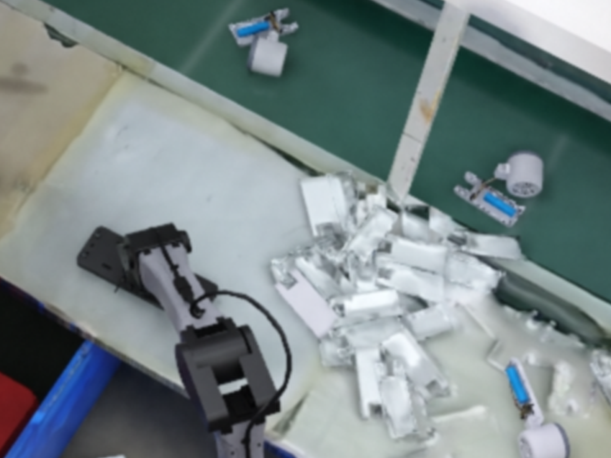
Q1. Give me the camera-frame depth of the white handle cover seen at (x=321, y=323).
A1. 214 centimeters.

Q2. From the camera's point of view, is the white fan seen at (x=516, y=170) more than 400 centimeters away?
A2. No.

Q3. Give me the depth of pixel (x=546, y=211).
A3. 233 centimeters.

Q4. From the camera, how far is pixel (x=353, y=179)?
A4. 228 centimeters.

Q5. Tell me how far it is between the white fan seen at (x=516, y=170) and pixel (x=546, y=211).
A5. 8 centimeters.

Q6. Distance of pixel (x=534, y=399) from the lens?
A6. 210 centimeters.

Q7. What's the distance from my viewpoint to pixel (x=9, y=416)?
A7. 235 centimeters.

